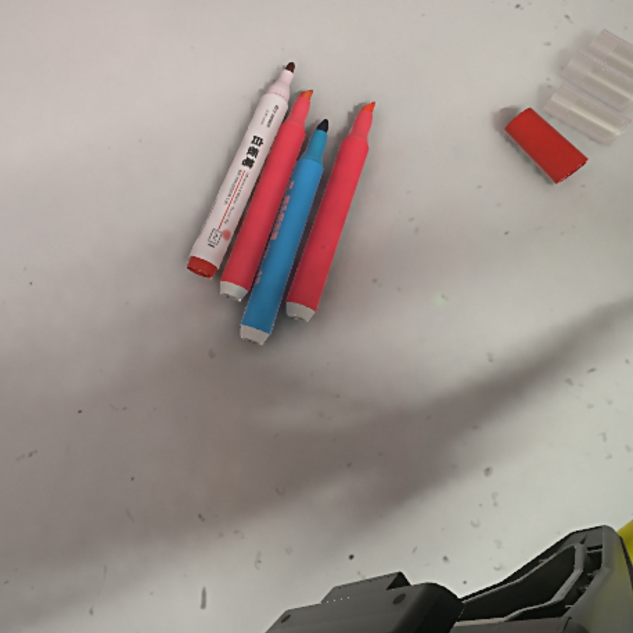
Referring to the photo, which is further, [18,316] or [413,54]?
[413,54]

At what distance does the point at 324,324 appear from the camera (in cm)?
25.7

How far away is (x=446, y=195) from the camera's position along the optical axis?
27.1cm

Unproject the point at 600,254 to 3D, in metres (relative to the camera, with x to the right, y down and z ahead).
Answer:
(0.132, -0.033, 0.268)

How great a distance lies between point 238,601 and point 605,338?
0.203 m

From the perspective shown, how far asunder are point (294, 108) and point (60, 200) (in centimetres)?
14.2

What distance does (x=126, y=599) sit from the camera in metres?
0.232

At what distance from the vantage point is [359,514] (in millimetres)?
243

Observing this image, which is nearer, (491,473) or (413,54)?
(491,473)

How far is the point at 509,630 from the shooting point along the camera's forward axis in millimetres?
121

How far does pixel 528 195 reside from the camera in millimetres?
272

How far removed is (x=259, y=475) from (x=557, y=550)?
0.118 meters

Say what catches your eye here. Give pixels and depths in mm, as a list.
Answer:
- clear pen cap (605,83): 269 mm
- red pen (302,286): 243 mm
- blue pen (269,299): 242 mm

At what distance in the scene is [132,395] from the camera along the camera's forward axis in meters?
0.247

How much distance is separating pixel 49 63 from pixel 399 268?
24.8 centimetres

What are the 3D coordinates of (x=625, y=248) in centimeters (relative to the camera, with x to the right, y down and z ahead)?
(14.4, -3.5, 26.9)

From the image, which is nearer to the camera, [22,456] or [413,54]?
[22,456]

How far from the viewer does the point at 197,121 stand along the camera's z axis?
274 millimetres
